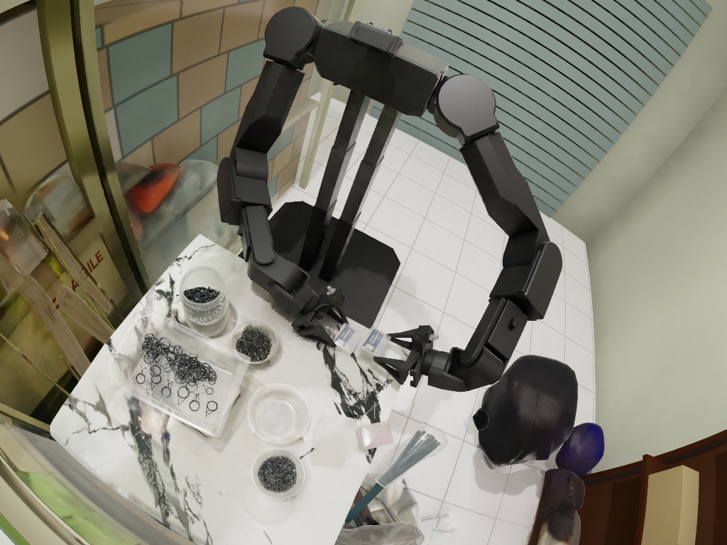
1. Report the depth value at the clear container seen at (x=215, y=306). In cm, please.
60.1
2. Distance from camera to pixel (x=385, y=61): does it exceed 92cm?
Nope.
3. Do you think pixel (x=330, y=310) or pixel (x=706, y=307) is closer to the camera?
pixel (x=330, y=310)
